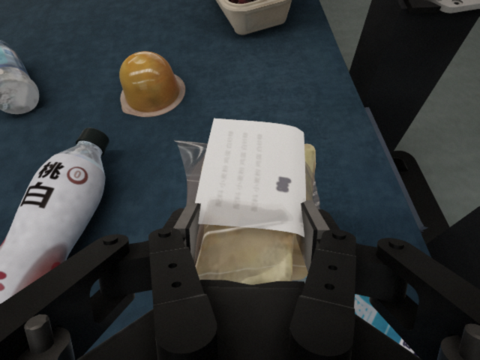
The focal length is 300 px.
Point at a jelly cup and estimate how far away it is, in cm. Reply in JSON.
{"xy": [159, 90], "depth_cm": 38.7}
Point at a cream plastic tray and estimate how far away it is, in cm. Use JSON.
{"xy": [265, 15], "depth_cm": 46.6}
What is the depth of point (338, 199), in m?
0.325
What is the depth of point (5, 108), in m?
0.396
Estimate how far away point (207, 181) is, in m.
0.155
